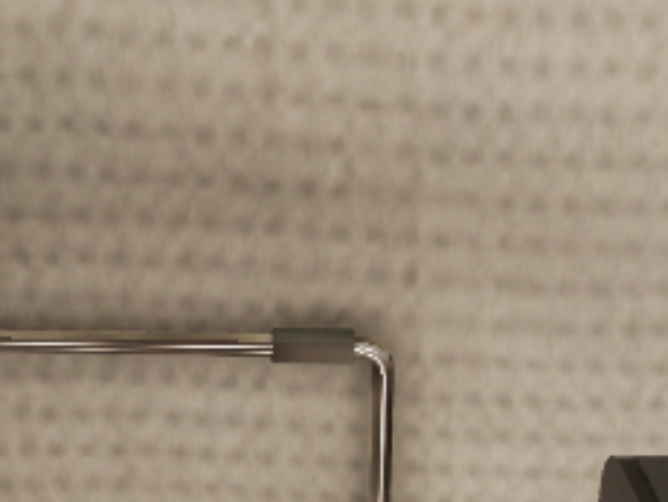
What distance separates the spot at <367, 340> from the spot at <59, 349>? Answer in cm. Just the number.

7.5

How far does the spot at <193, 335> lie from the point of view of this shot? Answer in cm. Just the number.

38.6

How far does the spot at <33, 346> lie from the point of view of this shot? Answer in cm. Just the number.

38.2

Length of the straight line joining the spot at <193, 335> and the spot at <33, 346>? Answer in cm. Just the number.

3.9

